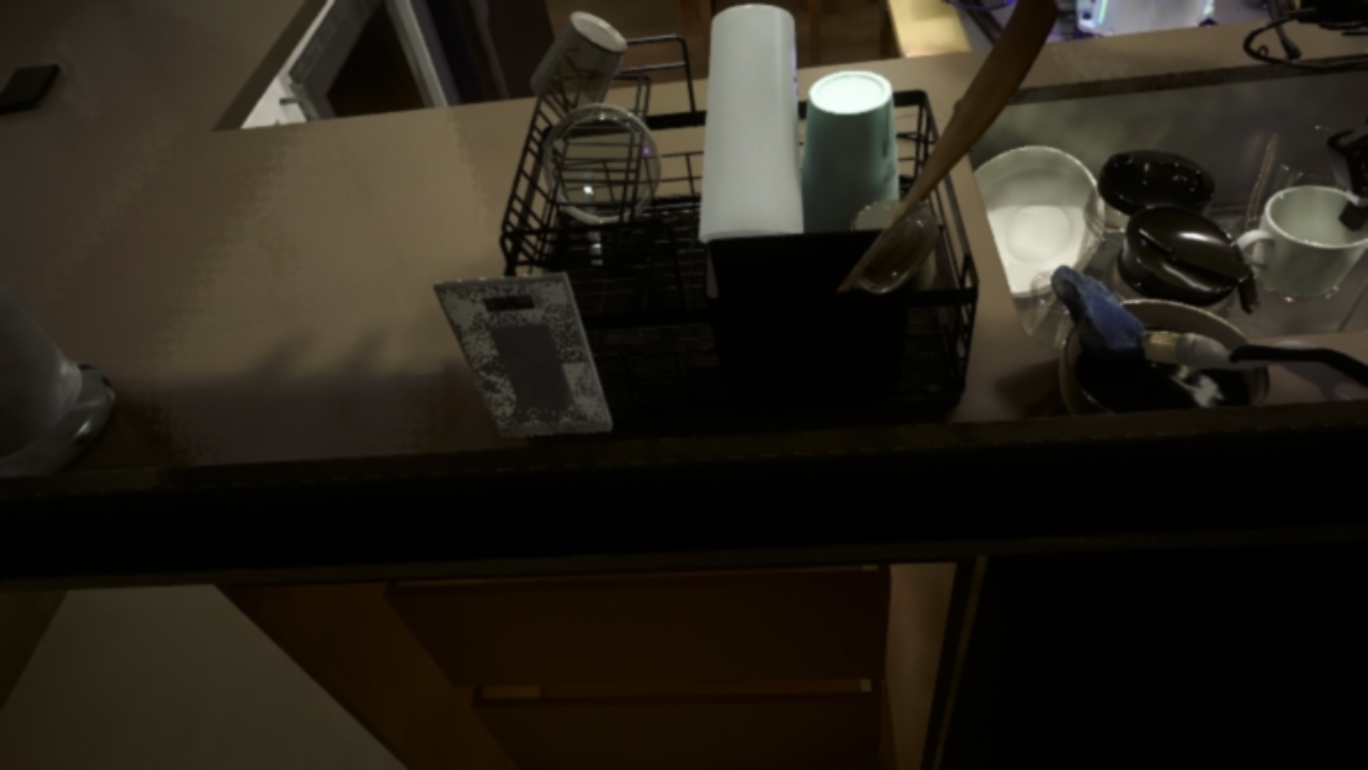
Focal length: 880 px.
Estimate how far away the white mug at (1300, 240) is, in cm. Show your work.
Actual size ≈ 8.9 cm
Opposite edges: (1264, 212), (1345, 274)
Apparent size = √((1345 − 1264)² + (274 − 212)²) = 102 px
Distance = focal length × actual size / apparent size = 880 × 8.9 / 102 = 76.8 cm
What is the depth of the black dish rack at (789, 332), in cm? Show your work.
Actual size ≈ 37.3 cm
Opposite edges: (502, 249), (972, 338)
Apparent size = √((972 − 502)² + (338 − 249)²) = 478 px
Distance = focal length × actual size / apparent size = 880 × 37.3 / 478 = 68.7 cm
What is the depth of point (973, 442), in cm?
52.7
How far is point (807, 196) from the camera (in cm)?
76.3
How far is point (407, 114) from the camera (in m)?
1.098
